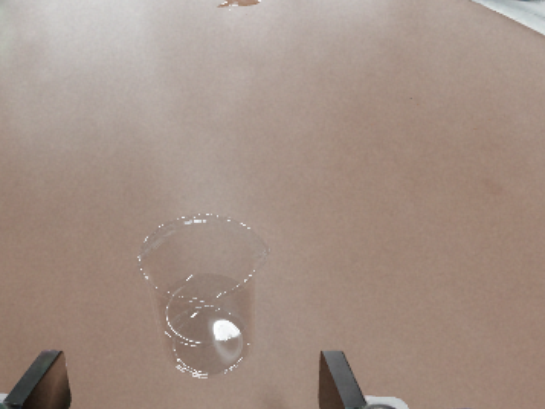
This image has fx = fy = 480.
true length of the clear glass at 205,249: 7.1 cm
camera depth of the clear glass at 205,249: 20.8 cm
